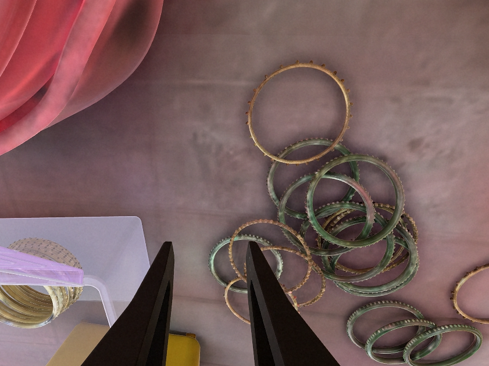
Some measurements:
Is the pink container located at column 125, row 37 less than 40 mm from where the fingers end? Return a boolean.
Answer: False
Which is closer to the gripper's fingertips, pixel column 147, row 7 or pixel column 322, row 29?
Answer: Pixel column 147, row 7
